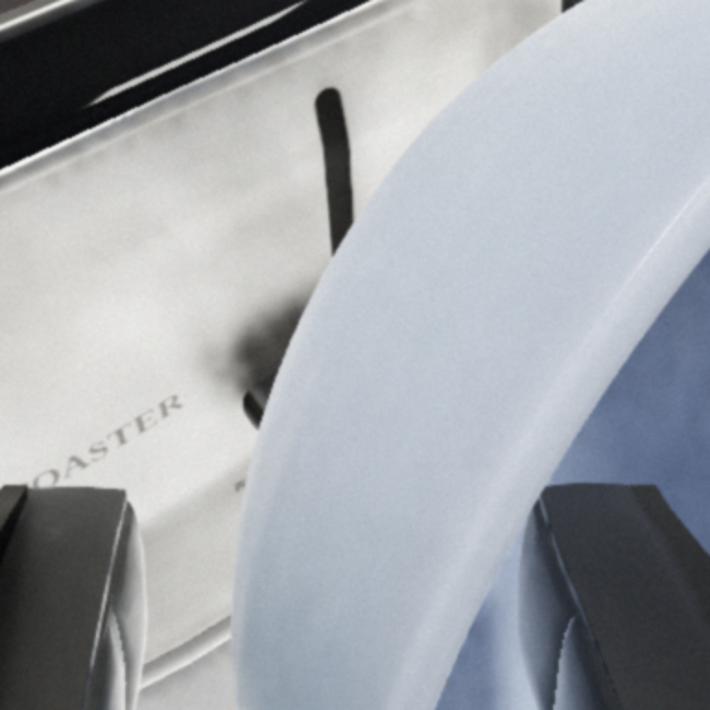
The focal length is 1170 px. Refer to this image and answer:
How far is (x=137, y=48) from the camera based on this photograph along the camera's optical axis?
6.68 inches

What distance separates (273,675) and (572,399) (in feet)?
0.105

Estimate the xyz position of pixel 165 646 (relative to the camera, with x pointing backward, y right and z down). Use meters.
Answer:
(-0.260, -0.042, 0.065)

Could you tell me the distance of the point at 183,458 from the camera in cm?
23.8

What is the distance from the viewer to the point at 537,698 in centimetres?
11.2

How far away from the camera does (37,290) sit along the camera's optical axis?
18.8 cm

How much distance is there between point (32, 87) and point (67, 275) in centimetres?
3.5

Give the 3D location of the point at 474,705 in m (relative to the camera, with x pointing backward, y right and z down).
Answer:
(-0.151, 0.015, 0.045)

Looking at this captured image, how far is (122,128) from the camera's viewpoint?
17.0cm

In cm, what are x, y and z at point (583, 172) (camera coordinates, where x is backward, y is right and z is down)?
(-7.0, 1.4, -1.1)

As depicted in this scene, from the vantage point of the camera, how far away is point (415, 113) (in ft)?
0.694

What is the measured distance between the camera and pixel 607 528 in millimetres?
116

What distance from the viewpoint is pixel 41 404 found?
0.670 feet

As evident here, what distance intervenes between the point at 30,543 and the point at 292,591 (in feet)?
0.129

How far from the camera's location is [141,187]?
188 millimetres

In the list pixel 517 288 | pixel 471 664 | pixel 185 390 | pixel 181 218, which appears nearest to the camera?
pixel 517 288

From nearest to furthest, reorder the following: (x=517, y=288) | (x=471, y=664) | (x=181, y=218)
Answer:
(x=517, y=288), (x=471, y=664), (x=181, y=218)

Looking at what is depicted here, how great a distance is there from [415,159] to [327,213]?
12.8 centimetres

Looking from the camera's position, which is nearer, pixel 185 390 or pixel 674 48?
pixel 674 48

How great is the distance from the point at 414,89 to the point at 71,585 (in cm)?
13.0

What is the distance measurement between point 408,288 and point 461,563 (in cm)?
2.1
